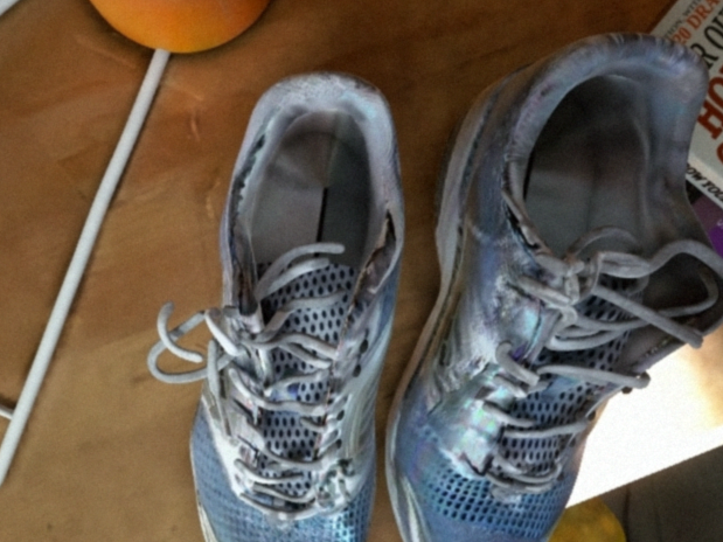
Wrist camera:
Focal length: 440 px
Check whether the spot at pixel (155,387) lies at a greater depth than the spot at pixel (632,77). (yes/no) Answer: Yes.
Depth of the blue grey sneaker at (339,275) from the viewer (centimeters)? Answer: About 16.6 cm.
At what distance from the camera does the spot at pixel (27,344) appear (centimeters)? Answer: About 24.3 cm.
